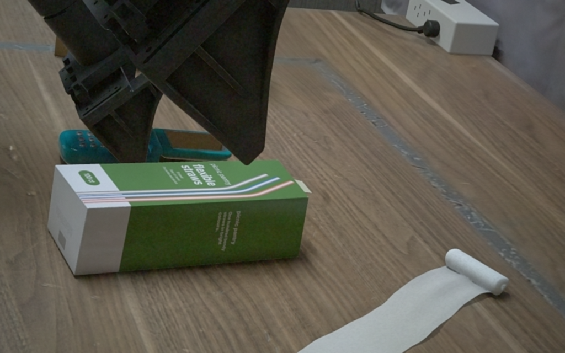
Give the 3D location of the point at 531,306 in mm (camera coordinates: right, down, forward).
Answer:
(201, 106, 978)

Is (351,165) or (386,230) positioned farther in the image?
(351,165)

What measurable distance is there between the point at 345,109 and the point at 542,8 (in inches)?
13.91

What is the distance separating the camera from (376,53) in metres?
1.528

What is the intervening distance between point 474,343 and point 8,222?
1.234 feet

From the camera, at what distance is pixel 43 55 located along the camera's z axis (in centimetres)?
131.5

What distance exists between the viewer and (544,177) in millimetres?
1240

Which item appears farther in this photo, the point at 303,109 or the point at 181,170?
the point at 303,109

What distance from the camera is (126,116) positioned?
3.390 ft

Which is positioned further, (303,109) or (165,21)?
(303,109)

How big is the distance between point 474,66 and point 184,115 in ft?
1.573

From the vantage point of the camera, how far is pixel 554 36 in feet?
4.906

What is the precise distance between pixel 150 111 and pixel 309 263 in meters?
0.191

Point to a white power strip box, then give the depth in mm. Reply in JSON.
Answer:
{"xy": [473, 34], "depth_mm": 1578}

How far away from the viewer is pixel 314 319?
0.901 meters

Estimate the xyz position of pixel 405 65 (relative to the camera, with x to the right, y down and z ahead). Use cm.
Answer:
(15.3, -13.8, 150.2)

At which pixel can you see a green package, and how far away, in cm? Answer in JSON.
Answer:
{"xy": [209, 230], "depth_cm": 93.3}

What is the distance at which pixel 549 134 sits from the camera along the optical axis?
1.361m

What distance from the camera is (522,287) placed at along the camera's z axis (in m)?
1.007
